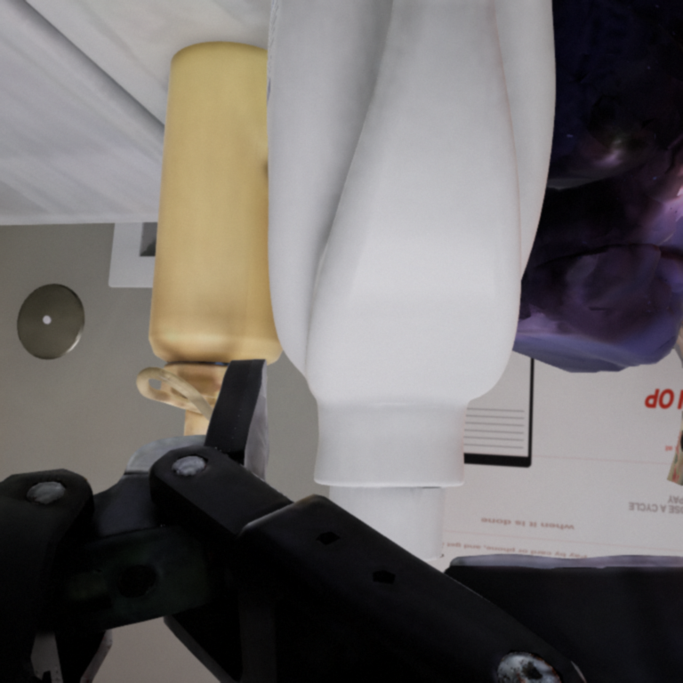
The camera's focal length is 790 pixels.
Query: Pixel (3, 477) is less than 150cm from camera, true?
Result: Yep
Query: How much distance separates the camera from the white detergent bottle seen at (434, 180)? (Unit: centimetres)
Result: ~21.6cm
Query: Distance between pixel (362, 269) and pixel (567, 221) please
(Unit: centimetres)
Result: ~19.2cm
